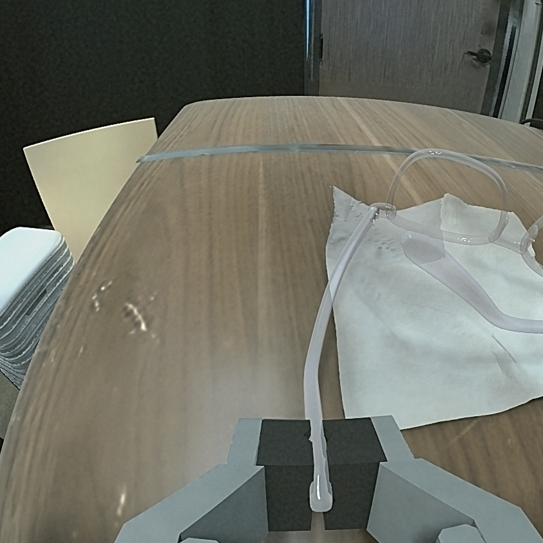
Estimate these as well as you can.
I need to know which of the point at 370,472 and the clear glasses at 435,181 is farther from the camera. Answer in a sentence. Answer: Comparing the clear glasses at 435,181 and the point at 370,472, the more distant object is the clear glasses at 435,181.
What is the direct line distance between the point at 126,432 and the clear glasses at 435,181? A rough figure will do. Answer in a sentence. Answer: The distance from the point at 126,432 to the clear glasses at 435,181 is 17 centimeters.
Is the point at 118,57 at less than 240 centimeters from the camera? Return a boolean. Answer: True
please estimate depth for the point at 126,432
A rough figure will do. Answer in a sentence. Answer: In camera coordinates, the point at 126,432 has a depth of 11 centimeters.
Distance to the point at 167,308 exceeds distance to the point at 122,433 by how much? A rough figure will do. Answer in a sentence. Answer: Depth-wise, the point at 167,308 exceeds the point at 122,433 by 4 centimeters.
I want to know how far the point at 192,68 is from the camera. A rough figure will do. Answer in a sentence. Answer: In camera coordinates, the point at 192,68 has a depth of 136 centimeters.
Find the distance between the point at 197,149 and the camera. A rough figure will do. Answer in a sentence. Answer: The camera's distance to the point at 197,149 comes out to 30 centimeters.
